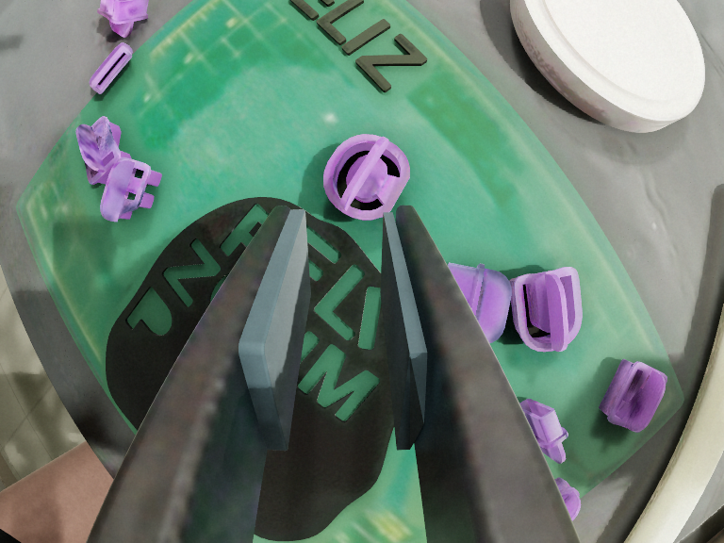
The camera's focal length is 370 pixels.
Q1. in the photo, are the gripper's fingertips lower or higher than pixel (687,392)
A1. Higher.

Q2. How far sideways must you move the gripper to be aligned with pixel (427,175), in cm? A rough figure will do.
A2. Right: 3 cm.

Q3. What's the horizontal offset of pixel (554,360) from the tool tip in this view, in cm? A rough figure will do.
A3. Right: 8 cm.

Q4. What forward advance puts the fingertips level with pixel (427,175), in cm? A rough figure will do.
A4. 6 cm.

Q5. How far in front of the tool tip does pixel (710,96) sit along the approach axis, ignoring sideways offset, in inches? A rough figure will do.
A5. 3 in.

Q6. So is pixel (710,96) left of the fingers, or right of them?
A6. Right.

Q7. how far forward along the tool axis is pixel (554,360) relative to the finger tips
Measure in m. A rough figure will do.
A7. 0.02 m.

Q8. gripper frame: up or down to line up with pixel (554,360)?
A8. Down.

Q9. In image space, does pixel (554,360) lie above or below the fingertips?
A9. Below.

